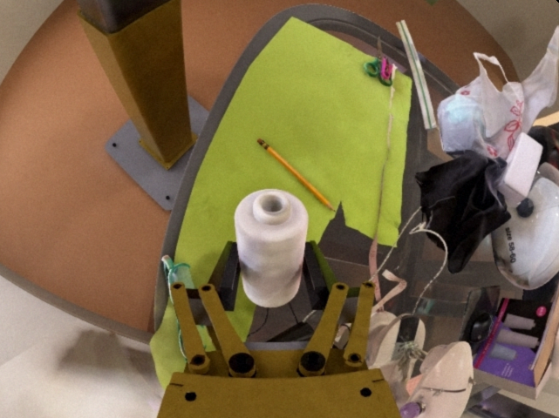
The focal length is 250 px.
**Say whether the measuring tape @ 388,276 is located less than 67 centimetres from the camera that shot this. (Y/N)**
Y.

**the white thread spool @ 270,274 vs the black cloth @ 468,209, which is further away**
The black cloth.

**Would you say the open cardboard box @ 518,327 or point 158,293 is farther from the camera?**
The open cardboard box @ 518,327.

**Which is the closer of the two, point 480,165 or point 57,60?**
Point 480,165.

